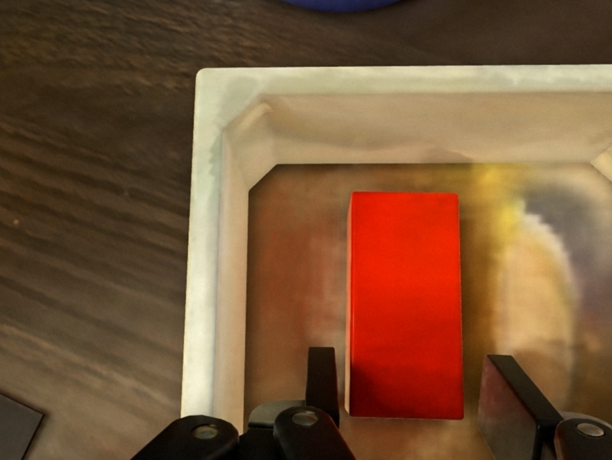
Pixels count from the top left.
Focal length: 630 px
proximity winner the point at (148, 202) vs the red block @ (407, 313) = red block @ (407, 313)
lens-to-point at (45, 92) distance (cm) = 21.7
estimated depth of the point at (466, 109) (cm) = 16.0
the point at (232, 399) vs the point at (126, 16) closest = point at (232, 399)
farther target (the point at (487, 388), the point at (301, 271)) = point at (301, 271)
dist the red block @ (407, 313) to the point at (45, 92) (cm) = 14.6
